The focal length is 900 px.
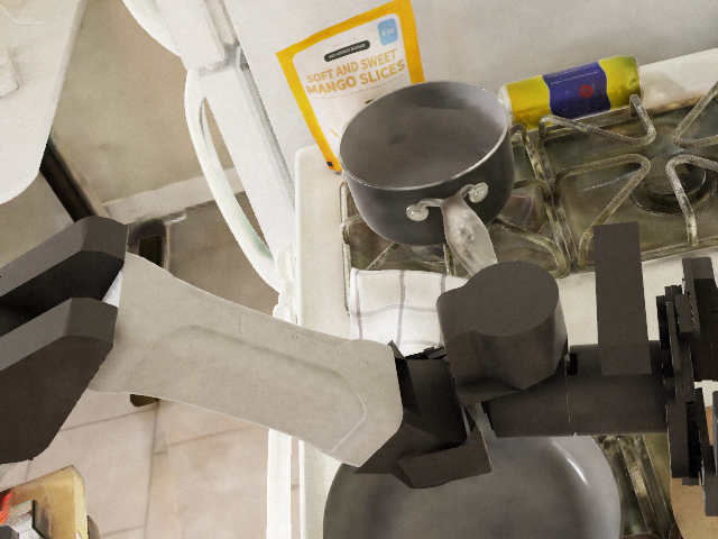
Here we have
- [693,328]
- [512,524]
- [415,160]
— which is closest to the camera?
[693,328]

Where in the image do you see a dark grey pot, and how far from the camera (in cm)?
(415, 160), 95.9 cm

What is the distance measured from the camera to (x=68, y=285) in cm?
49.5

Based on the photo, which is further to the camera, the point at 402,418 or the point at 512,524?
the point at 512,524

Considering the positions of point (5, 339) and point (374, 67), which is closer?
point (5, 339)

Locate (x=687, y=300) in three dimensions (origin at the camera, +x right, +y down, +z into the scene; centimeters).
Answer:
(19.3, 1.8, 53.0)

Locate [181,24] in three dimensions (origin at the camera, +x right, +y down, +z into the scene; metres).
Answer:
(-0.196, -0.271, 0.997)

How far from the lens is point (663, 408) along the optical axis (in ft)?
1.73

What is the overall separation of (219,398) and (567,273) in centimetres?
44.7

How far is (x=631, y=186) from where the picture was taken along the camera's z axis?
858 millimetres

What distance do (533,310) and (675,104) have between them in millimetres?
570

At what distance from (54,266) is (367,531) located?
1.035ft

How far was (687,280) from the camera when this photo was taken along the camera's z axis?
0.54 metres

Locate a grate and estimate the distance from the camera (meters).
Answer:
(581, 261), 0.839 meters

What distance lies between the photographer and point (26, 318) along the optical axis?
19.72 inches

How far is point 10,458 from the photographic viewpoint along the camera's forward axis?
49.8 centimetres

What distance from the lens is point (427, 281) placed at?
0.80 meters

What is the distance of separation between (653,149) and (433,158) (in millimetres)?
235

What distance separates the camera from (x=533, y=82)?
0.98 meters
